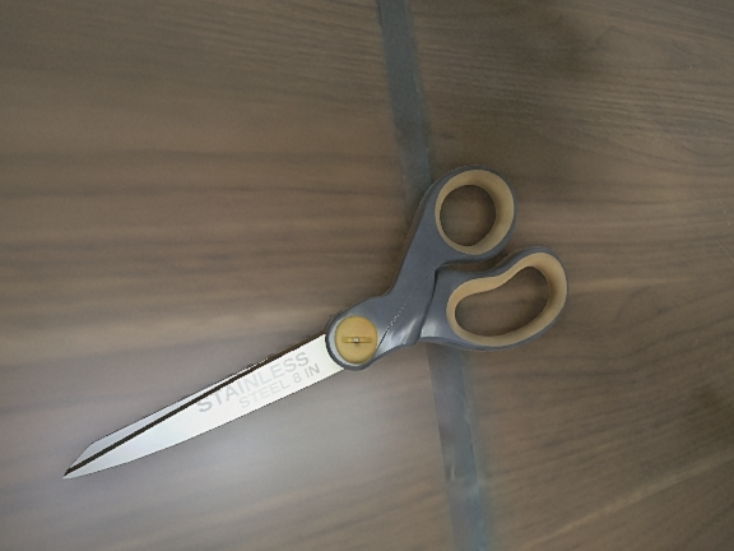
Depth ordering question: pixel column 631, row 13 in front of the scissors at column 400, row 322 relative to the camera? no
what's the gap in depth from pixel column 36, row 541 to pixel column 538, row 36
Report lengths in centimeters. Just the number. 11.5
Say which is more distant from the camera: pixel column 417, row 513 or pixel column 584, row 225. pixel column 584, row 225
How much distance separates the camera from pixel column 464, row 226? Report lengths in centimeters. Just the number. 20.4
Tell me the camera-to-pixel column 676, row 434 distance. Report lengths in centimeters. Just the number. 22.3
